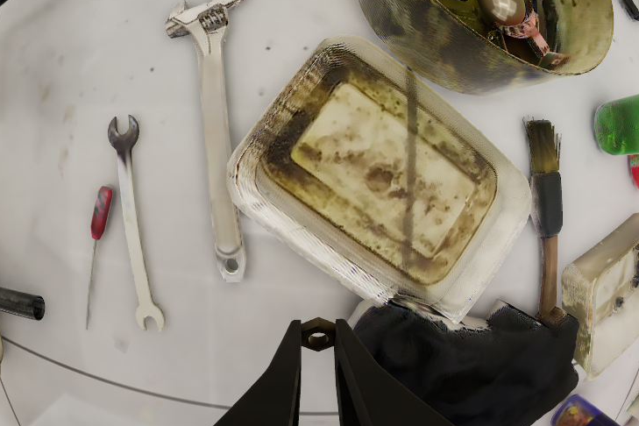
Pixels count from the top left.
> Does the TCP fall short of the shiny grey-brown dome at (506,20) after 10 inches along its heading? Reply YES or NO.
NO
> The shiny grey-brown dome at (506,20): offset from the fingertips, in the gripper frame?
5.5 inches right, 5.3 inches up, 4.8 inches forward
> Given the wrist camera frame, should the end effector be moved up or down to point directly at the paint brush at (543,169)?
Up
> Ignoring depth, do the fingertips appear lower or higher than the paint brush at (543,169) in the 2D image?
Lower
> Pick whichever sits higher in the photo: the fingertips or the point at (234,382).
The fingertips
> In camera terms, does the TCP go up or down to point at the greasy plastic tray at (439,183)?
Up
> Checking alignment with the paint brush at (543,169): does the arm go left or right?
Right
